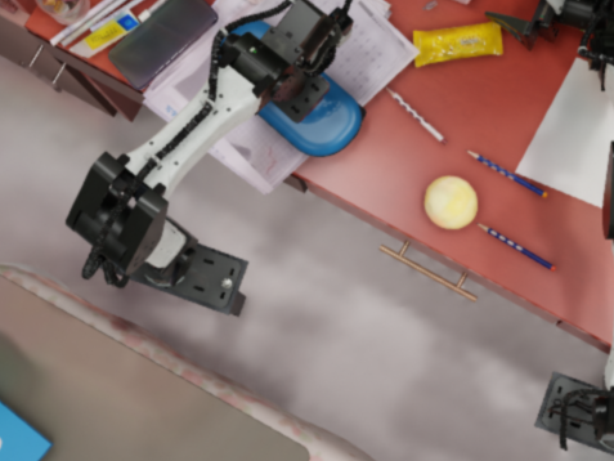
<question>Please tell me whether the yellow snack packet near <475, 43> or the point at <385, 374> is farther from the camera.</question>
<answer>the point at <385, 374></answer>
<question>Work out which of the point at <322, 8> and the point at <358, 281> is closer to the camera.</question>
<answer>the point at <322, 8></answer>
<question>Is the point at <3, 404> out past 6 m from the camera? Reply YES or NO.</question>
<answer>NO</answer>
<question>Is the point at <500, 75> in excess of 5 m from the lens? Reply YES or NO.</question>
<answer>NO</answer>
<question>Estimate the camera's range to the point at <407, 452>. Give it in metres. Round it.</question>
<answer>2.7 m</answer>
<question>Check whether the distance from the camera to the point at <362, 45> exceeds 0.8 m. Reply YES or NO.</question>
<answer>YES</answer>
